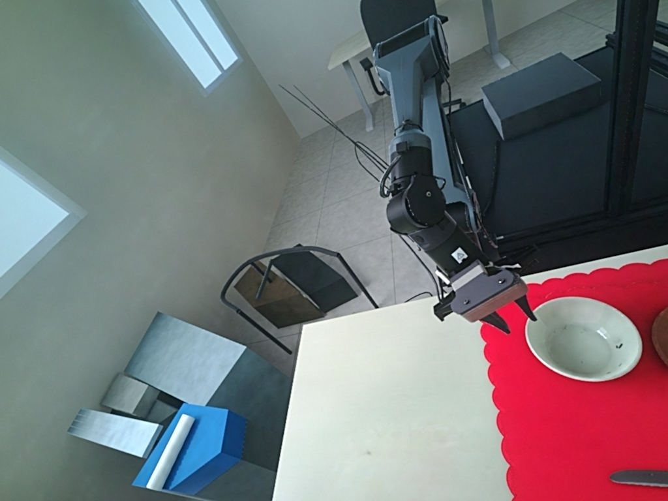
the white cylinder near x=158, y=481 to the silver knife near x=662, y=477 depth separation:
17 inches
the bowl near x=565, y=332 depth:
19 inches
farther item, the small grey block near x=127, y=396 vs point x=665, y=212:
the small grey block near x=127, y=396
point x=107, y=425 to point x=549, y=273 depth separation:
21 inches
